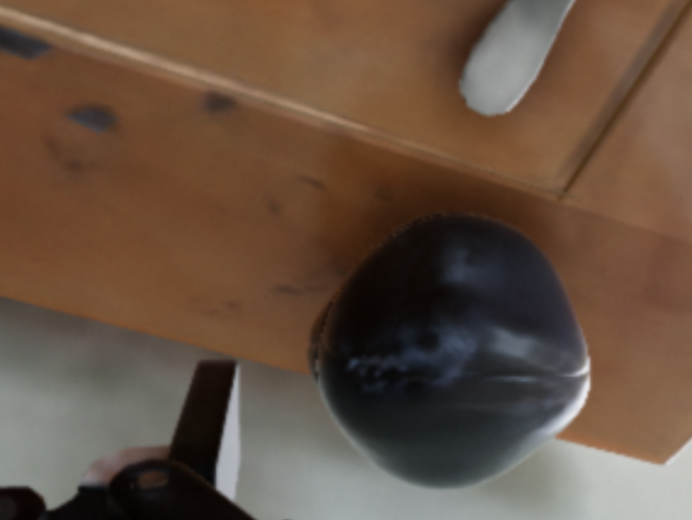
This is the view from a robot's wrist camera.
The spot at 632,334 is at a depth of 0.233 m.
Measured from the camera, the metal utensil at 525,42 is 0.173 m away.
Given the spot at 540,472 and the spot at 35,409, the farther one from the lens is the spot at 540,472.
